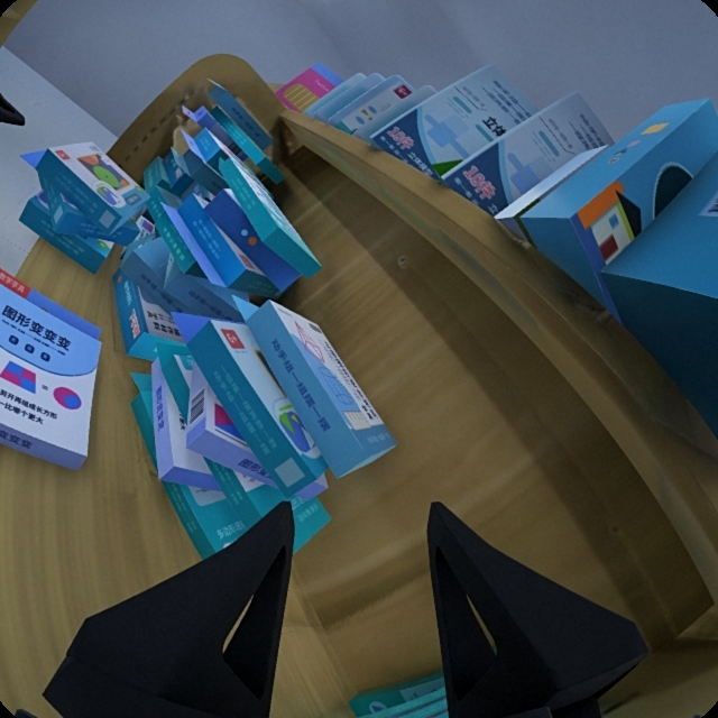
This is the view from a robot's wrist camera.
1. Compute the depth of the blue geometry box at pixel <342, 422> in camera coordinates. Report lengths in centimeters.
20.6 centimetres
2. what is distance of the slim teal box at pixel <257, 213> to the camera
Report lengths in centimeters.
28.2 centimetres
3. Depth reading at the teal puzzle box at pixel <248, 375>, in centimeters?
20.2 centimetres
4. How far from the camera would you say the surface at <336, 460> is, in centimeters?
20.4 centimetres
5. Say which is nearer to the lens: the surface at <470, 82> or the surface at <524, 568>.
The surface at <524, 568>
